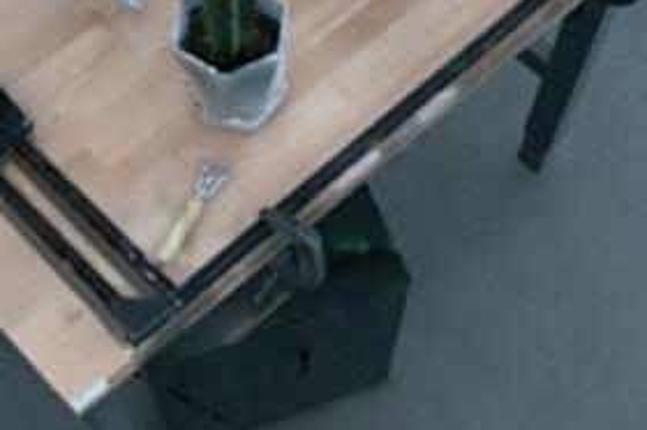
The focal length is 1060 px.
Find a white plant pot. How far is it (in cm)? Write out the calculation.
Pixel: (225, 86)
Edges: (175, 60), (286, 56)
Size in pixels = √((286 - 175)² + (60 - 56)²) = 111 px
True size ≈ 13.3 cm
Distance = focal length · true size / size in pixels = 1060 · 13.3 / 111 = 127.0 cm
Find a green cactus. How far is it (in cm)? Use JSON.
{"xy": [225, 5], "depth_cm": 119.6}
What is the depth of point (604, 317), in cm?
214.4
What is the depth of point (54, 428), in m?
2.127
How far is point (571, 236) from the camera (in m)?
2.216
